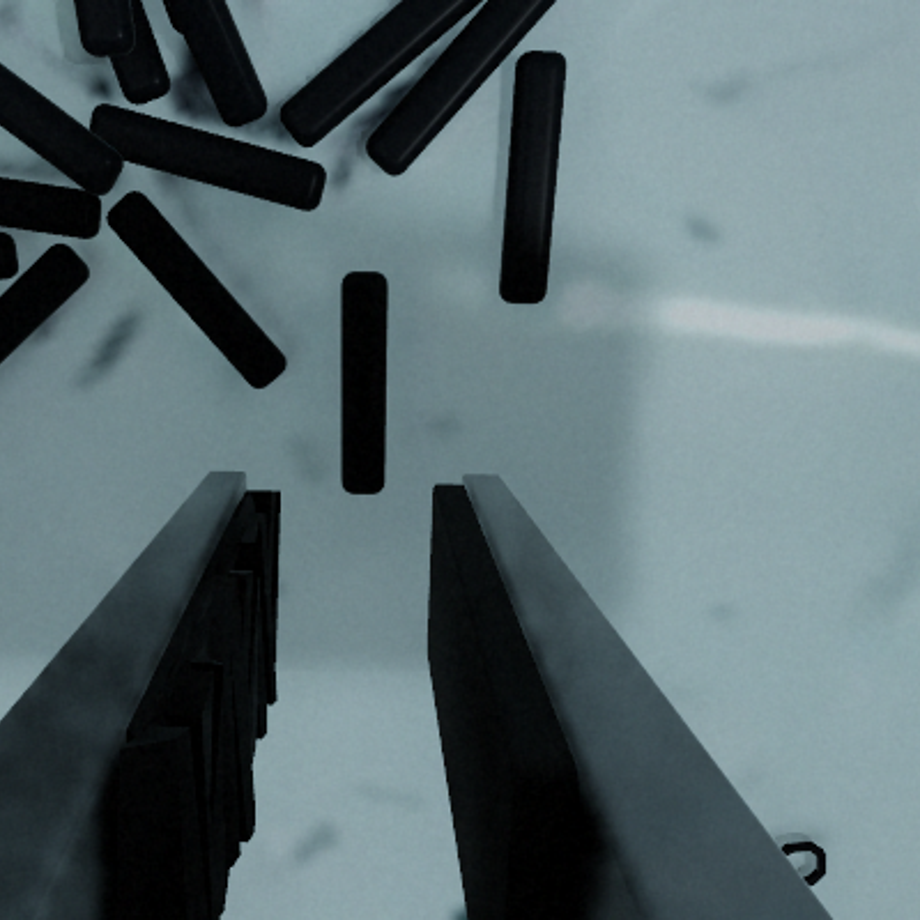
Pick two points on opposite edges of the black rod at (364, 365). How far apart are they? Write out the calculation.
True size ≈ 2.6 cm
Edge pixels: (364, 271), (364, 494)
Size in the image = 494 − 271 = 223 px
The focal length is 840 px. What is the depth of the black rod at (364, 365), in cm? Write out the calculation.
Distance = focal length × true size / size in the image = 840 × 2.6 / 223 = 9.8 cm
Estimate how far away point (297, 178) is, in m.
0.091
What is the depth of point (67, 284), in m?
0.095
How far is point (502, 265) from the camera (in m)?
0.094
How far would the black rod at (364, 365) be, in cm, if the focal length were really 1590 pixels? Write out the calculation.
Distance = focal length × true size / size in the image = 1590 × 2.6 / 223 = 18.5 cm
